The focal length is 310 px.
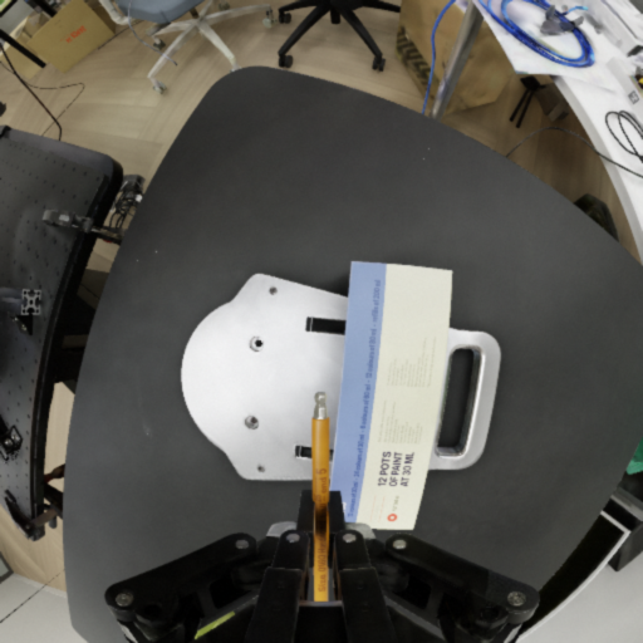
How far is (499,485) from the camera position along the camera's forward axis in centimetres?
26.2

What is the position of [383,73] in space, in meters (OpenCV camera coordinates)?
(0.258, -1.028, 1.004)

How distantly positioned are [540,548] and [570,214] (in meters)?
0.403

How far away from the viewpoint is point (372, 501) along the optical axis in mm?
210

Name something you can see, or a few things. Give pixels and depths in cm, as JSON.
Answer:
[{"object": "grey chair", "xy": [162, 21], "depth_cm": 63.3}, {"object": "black chair", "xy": [302, 28], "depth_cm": 86.5}]

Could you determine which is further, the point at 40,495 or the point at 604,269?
the point at 40,495

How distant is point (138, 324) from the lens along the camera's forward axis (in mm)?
294

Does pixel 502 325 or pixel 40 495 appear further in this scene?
pixel 40 495

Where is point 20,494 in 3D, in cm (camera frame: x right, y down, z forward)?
(-50.7, 29.1, 29.6)

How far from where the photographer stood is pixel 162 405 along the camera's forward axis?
29.2cm

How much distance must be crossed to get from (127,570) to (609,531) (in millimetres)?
1177

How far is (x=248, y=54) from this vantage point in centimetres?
105.5

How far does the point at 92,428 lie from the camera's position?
11.94 inches

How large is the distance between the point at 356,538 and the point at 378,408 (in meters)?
0.117

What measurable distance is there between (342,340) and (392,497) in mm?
132

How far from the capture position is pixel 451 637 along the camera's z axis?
0.185 feet

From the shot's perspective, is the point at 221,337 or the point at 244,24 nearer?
the point at 221,337

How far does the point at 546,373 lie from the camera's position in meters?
0.257
